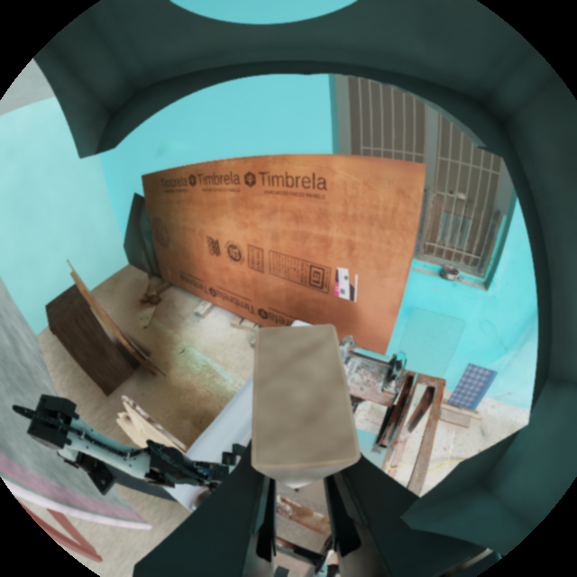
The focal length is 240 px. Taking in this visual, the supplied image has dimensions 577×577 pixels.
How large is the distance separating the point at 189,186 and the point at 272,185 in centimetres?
81.2

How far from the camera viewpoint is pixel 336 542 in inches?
1.99

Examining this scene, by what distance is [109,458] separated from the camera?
0.846 feet

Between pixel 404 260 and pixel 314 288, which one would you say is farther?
pixel 314 288

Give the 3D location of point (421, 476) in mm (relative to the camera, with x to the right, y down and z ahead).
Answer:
(406, 574, 482)

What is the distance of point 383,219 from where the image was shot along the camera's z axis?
1.039 metres

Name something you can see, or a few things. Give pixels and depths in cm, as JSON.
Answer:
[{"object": "brown plywood sheet", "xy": [241, 208], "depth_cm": 148.4}, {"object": "brown wooden stick", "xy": [297, 398], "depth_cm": 4.3}, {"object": "blue checked block", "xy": [474, 383], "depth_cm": 115.1}]

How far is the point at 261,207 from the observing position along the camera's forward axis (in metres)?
1.392

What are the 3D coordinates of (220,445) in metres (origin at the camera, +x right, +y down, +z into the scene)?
(-0.183, 0.422, 0.522)

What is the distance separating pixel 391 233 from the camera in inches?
41.37

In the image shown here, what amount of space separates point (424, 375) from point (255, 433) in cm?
98.0

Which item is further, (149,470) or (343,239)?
(343,239)

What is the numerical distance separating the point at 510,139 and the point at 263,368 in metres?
0.054

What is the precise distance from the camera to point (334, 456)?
34 millimetres

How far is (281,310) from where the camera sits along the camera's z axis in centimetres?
176.4

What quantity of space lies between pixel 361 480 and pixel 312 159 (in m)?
1.244

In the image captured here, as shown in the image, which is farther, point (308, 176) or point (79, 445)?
point (308, 176)

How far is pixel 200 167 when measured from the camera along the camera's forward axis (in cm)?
148.6
